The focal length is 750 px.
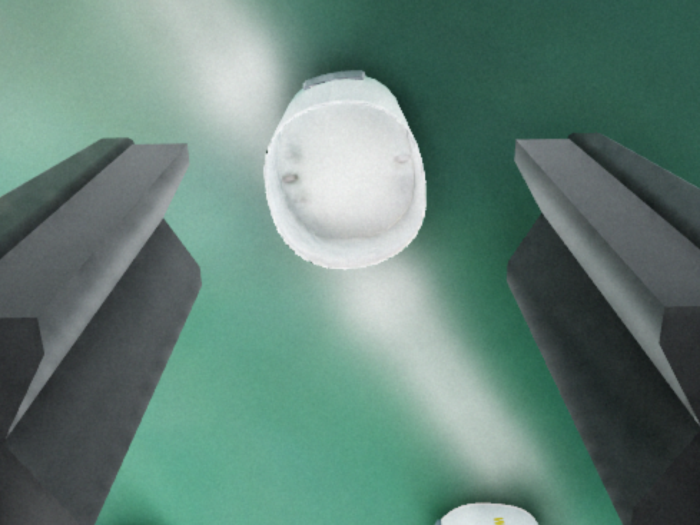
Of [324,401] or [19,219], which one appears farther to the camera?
[324,401]

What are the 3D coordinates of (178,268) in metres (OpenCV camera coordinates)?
(-0.024, 0.001, 0.104)

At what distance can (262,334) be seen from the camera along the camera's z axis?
17.9cm

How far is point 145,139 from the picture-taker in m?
0.161

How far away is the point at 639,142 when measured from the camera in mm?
161

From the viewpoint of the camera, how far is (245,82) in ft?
0.513

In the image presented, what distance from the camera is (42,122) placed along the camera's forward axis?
16.0 cm

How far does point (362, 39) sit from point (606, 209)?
3.59 inches

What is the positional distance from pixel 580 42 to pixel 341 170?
0.059m

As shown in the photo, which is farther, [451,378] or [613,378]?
[451,378]

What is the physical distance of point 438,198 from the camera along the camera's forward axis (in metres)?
0.166

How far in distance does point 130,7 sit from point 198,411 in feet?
0.312

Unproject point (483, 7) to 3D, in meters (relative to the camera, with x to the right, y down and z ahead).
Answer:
(0.027, -0.052, 0.151)

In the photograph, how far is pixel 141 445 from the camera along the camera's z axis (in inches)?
7.49

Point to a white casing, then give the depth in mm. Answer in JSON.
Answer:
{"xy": [374, 183], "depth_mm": 140}

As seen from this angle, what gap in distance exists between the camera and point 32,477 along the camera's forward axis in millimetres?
60

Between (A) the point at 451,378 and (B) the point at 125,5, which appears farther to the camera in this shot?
(A) the point at 451,378

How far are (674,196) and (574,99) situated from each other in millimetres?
88
